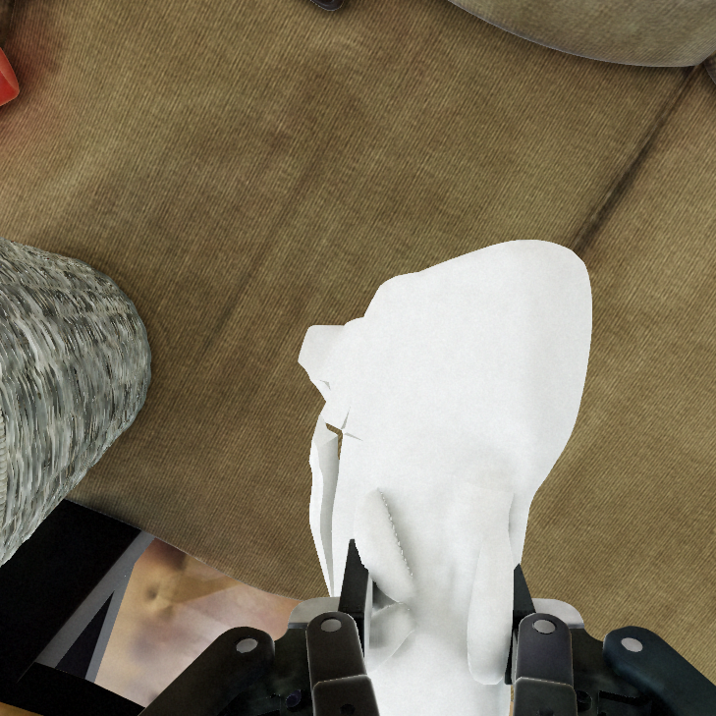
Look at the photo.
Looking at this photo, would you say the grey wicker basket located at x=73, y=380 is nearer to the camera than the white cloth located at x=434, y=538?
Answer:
no
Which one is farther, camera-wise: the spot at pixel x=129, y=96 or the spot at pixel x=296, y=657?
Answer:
the spot at pixel x=129, y=96
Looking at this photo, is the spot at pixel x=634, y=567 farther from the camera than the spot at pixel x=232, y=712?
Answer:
yes
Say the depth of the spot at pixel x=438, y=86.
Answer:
530 millimeters
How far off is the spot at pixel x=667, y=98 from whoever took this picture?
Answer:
535 millimeters
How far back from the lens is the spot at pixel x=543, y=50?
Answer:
525 millimeters
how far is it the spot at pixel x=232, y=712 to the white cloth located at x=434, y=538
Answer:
66 millimeters
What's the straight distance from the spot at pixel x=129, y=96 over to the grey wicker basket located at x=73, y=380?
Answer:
266 millimeters
